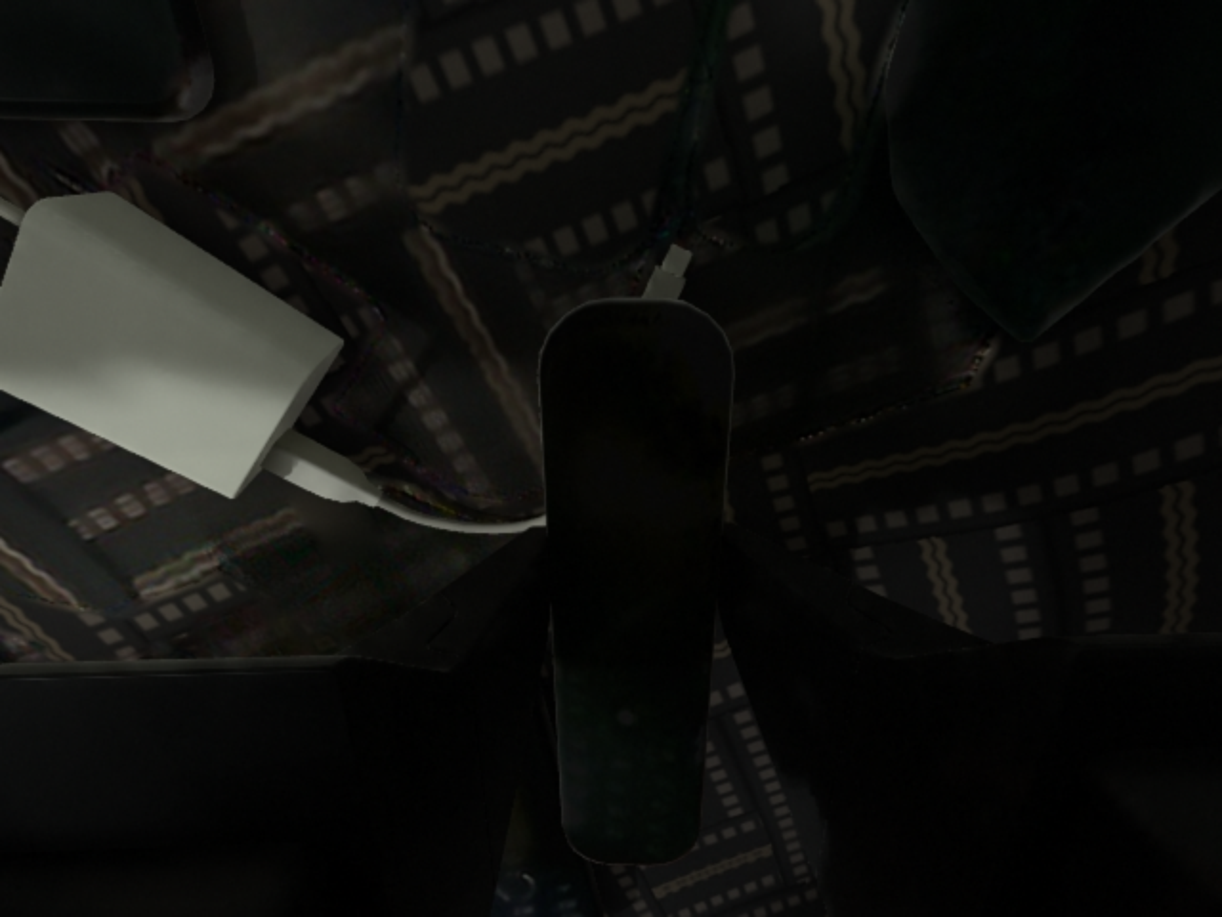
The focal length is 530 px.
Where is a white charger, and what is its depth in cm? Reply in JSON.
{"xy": [167, 356], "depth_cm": 11.4}
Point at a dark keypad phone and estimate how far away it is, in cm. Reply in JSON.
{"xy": [627, 715], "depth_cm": 11.0}
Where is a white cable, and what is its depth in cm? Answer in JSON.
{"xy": [321, 467], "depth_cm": 14.2}
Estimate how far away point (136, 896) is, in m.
0.034
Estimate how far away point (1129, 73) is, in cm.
9.7
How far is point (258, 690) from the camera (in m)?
0.033
